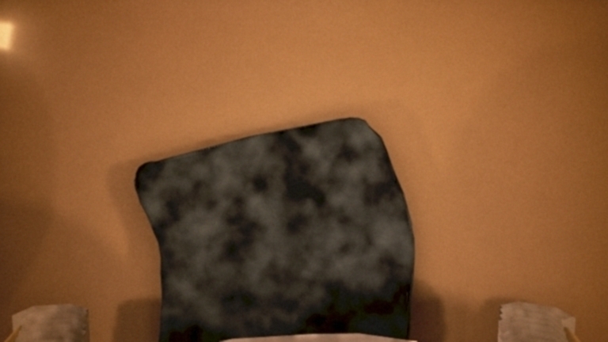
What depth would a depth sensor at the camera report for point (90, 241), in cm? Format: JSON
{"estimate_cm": 20.6}
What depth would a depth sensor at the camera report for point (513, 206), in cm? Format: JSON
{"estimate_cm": 19.6}
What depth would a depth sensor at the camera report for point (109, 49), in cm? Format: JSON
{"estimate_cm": 21.3}
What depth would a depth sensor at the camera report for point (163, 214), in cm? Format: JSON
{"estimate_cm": 17.7}
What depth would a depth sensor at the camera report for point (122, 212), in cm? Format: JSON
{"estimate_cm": 20.6}
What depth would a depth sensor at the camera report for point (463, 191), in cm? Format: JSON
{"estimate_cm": 19.8}
